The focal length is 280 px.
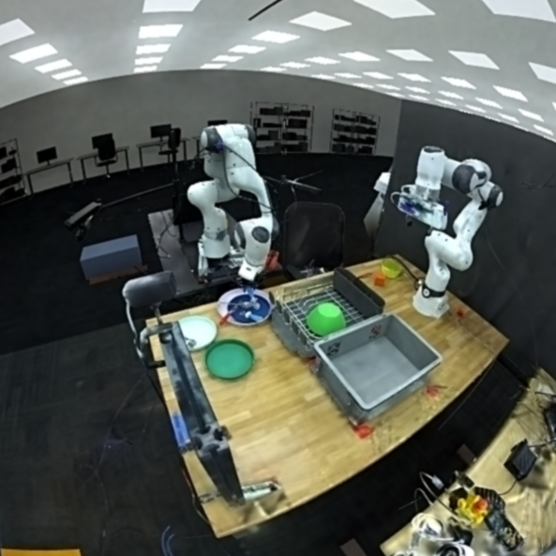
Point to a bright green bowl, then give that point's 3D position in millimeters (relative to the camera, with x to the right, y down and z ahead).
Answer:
[331,323], at (198, 166, 1026)

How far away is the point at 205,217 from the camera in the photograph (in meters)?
1.31

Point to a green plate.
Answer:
[233, 365]

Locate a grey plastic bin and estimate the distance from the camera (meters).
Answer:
[384, 374], 0.951 meters

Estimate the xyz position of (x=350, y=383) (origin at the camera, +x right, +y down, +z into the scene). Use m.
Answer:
(0.254, 0.365, 0.920)

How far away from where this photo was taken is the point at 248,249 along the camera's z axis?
1.03m

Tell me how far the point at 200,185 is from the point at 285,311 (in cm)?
69.3

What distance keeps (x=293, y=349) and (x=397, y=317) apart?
43.0 centimetres

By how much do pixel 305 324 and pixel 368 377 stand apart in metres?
0.32

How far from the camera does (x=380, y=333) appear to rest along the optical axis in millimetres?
1088

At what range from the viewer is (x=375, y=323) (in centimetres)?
102.7

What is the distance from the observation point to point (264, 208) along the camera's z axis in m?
1.08

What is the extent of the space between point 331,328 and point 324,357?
0.594 ft

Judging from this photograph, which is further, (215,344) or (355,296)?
(355,296)

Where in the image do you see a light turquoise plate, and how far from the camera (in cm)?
(188,324), 111.5 cm

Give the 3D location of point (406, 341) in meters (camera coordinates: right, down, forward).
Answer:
(0.503, 0.246, 1.008)

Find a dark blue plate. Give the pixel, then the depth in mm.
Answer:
[262,305], 1247 mm

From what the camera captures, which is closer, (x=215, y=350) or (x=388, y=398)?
(x=388, y=398)

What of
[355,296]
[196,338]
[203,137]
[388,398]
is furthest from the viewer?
[355,296]

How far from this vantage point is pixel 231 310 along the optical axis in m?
1.17

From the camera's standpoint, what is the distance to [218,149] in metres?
0.96

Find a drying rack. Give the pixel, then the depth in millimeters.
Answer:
[304,338], 925 millimeters

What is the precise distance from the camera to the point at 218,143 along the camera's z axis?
3.045 ft
